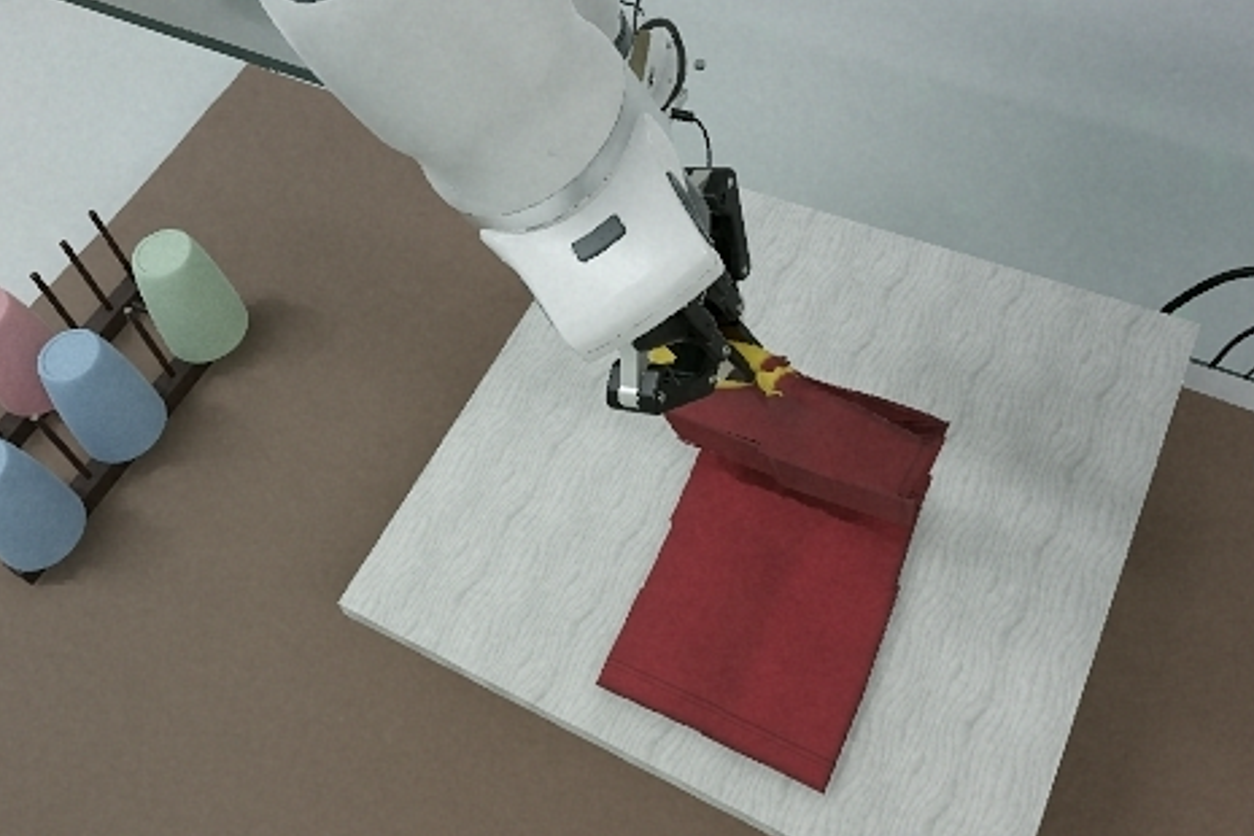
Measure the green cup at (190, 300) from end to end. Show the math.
True span ≈ 12.5 cm
Opposite edges: (151, 234), (223, 355)
Span in the image = √((223 − 151)² + (355 − 234)²) = 141 px
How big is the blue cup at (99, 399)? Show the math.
True span ≈ 12.2 cm
Opposite edges: (45, 345), (147, 447)
Span in the image = √((147 − 45)² + (447 − 345)²) = 144 px
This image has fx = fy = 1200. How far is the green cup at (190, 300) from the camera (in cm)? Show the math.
Depth = focal length × true span / span in the image = 1200 × 12.5 / 141 = 106.4 cm
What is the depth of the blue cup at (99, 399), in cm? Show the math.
Depth = focal length × true span / span in the image = 1200 × 12.2 / 144 = 101.7 cm
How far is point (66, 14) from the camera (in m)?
1.438
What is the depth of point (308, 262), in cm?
115.1
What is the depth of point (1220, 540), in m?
0.862
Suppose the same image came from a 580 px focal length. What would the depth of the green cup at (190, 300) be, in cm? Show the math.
Depth = focal length × true span / span in the image = 580 × 12.5 / 141 = 51.4 cm
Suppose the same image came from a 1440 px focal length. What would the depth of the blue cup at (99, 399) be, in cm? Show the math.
Depth = focal length × true span / span in the image = 1440 × 12.2 / 144 = 122.0 cm
